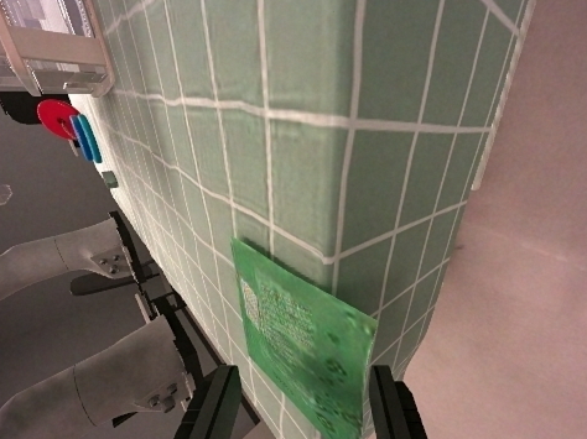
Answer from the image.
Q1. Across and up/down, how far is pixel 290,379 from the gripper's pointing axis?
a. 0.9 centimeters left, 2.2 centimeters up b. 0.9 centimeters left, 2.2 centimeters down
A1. b

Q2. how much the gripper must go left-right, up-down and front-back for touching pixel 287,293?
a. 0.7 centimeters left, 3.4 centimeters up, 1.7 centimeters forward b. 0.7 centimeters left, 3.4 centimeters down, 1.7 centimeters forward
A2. a

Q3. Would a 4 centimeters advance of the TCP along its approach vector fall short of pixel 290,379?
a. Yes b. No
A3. b

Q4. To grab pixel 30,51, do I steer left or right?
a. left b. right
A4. a

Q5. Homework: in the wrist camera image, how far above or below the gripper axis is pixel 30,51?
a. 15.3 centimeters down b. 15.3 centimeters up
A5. b

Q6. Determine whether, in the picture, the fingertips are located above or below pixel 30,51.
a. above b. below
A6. b

